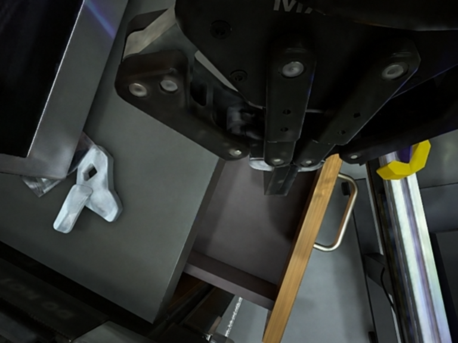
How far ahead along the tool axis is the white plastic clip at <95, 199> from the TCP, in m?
0.163 metres
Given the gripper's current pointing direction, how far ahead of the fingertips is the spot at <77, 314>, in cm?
16.7 centimetres
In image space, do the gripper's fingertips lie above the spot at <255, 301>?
yes
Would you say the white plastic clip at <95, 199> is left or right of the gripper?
left
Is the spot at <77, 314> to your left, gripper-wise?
yes
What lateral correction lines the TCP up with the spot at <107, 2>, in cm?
left 15.2 centimetres
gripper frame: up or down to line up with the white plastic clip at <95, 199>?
up
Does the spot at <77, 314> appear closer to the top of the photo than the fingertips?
no
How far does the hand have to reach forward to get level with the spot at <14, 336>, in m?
0.135 metres
